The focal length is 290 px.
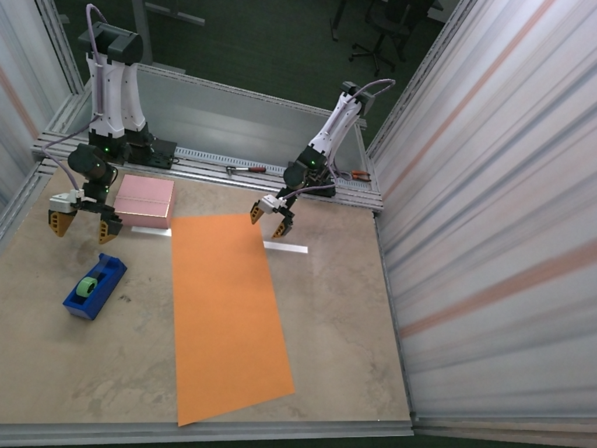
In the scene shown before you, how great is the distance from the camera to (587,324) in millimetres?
492

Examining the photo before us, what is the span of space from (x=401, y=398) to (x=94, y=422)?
753mm

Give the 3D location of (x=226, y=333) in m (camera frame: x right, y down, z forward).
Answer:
(-0.194, 0.294, 0.780)

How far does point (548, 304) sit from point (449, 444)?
1.434m

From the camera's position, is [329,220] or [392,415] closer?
[392,415]

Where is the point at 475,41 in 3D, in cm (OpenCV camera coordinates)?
(51.2, -52.9, 83.9)

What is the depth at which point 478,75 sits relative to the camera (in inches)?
31.86

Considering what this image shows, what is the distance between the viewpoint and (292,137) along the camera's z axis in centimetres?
129.0

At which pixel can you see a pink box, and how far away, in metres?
(133,200), 0.840 metres

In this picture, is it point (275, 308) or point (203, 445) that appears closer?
point (275, 308)

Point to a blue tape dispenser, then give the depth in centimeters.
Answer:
[88,288], 69.1 centimeters

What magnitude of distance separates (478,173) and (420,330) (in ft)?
1.592

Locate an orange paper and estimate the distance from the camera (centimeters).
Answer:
[227, 319], 79.9 centimeters

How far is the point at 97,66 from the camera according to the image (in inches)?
25.49

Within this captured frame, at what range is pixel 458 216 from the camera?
805 millimetres

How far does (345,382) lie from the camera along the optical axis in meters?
0.797

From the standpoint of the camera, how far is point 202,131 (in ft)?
3.802

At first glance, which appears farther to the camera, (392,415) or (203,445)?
(203,445)

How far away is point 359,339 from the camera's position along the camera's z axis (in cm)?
87.3

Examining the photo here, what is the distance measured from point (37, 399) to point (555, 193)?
1143mm
